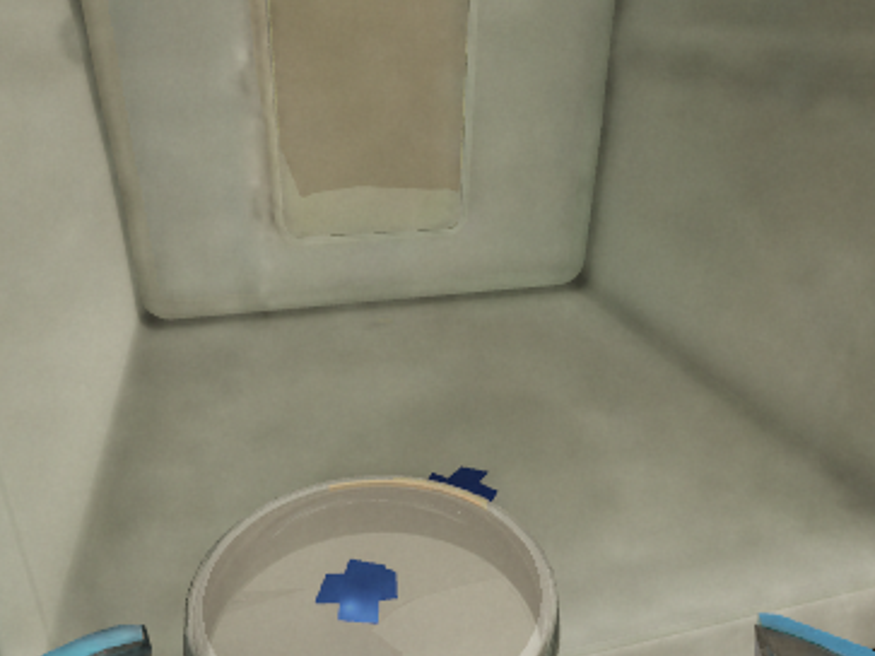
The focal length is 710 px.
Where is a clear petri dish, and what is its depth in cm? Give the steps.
Position in the image: (360, 654)
Edges: (183, 629), (559, 629)
Size in pixels = 559 − 183 = 376 px
Actual size ≈ 8.7 cm
Distance = focal length × actual size ÷ size in pixels = 710 × 8.7 ÷ 376 = 16.4 cm
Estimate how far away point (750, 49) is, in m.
0.293
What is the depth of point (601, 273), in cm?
42.7
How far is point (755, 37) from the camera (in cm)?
28.6
